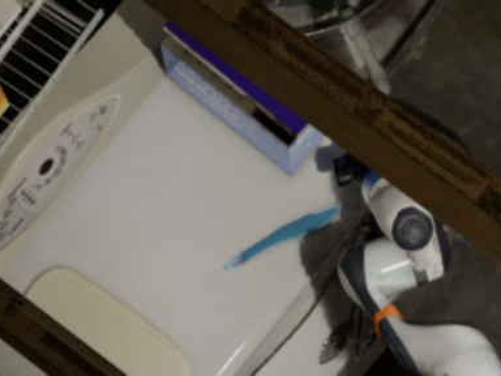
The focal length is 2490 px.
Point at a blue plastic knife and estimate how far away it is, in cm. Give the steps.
Location: (315, 222)
Opposite edges: (224, 265), (338, 208)
Apparent size = sqrt((338 - 224)^2 + (265 - 208)^2) = 127 px
True size: about 22.1 cm
Depth = focal length * true size / apparent size = 2490 * 22.1 / 127 = 433.3 cm
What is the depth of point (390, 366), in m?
5.177
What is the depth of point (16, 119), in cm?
420.6
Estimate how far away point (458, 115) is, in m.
5.290
